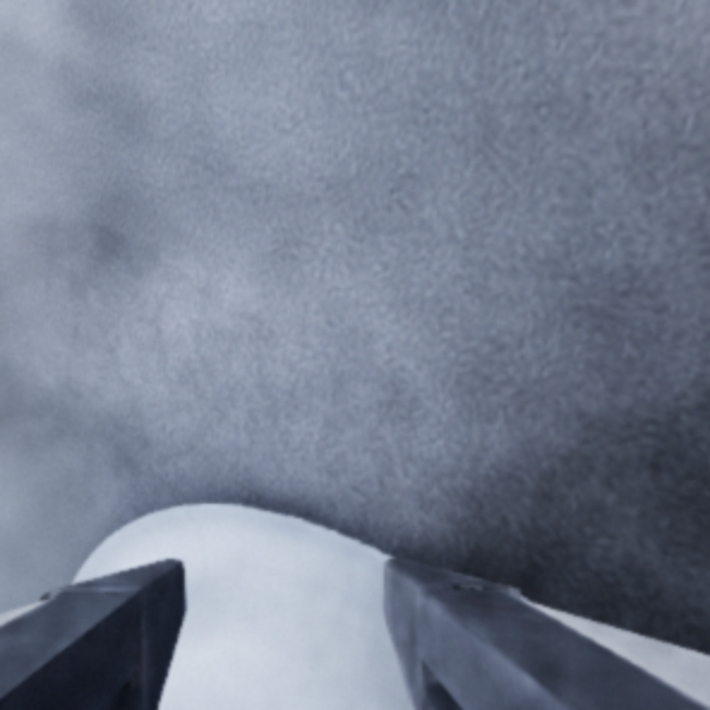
How far off is the point at [663, 68] from whoever took this picture? (Unit: inches) 3.9
If I'm looking through this camera, how far away is the point at [502, 313]? (Unit: inches) 4.7
How far back from the lens is the point at [708, 672]? (Unit: inches) 2.7
